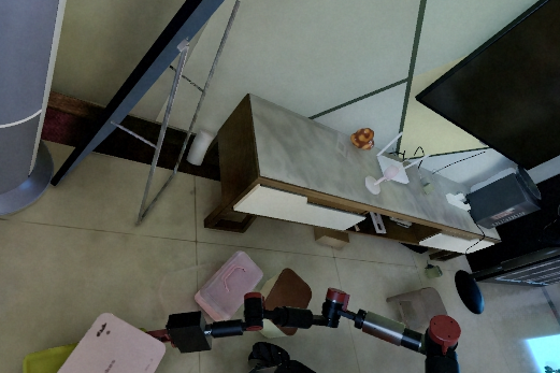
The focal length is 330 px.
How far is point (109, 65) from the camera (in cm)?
113.4
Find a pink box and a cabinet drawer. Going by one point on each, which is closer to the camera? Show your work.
Pink box: at (231, 274), depth ≈ 125.5 cm
Cabinet drawer: at (431, 241), depth ≈ 202.0 cm
Depths: 125.5 < 202.0
Answer: pink box
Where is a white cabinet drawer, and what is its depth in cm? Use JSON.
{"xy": [299, 205], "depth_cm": 133.9}
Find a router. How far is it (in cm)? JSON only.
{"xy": [402, 178], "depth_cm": 170.5}
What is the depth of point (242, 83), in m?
1.282
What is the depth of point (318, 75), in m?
1.302
